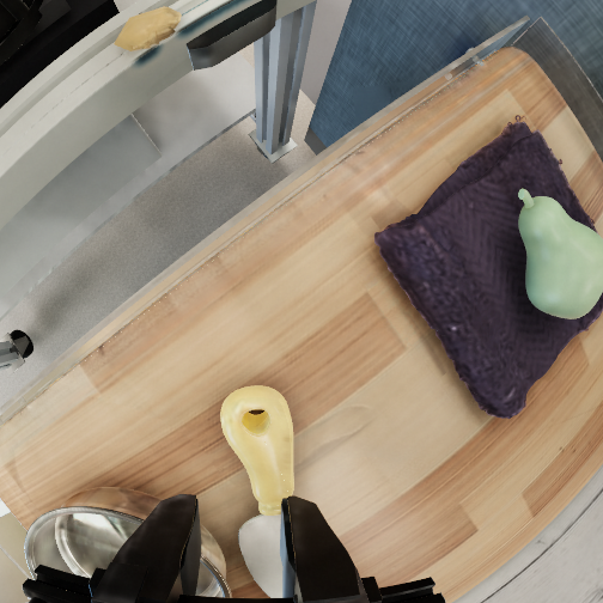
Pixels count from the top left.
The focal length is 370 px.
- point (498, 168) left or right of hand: right
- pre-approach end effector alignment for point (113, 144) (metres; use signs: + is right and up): [-0.150, +0.219]
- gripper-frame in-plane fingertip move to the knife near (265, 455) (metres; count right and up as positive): [+0.009, +0.013]
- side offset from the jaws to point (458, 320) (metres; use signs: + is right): +0.085
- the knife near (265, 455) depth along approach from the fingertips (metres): 0.023
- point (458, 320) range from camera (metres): 0.129
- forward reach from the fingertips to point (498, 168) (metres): 0.033
